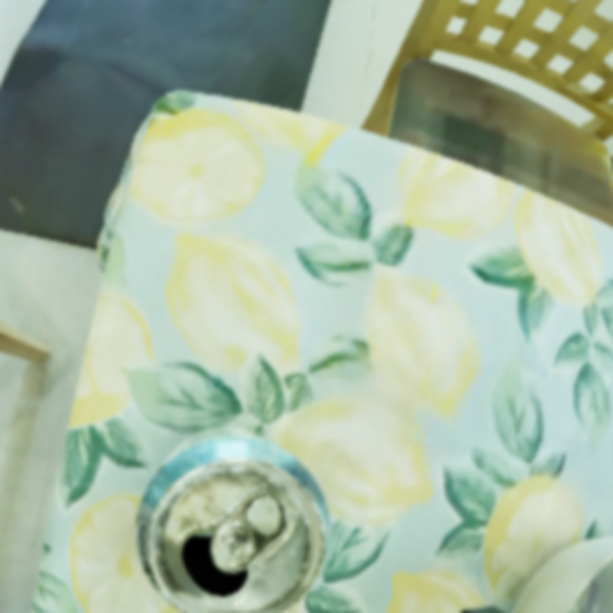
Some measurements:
| the soda can at pixel (246, 542) distance from viewpoint | 0.151 m |
| depth to pixel (604, 387) | 0.317 m |
| further back: pixel (593, 223) or pixel (294, 308) | pixel (593, 223) |
| the soda can at pixel (246, 542) → pixel (294, 308) length | 0.154 m |
| viewer distance to pixel (355, 260) | 0.298 m |
| depth of pixel (70, 98) | 1.064 m |
| camera range to pixel (535, 586) | 0.265 m |
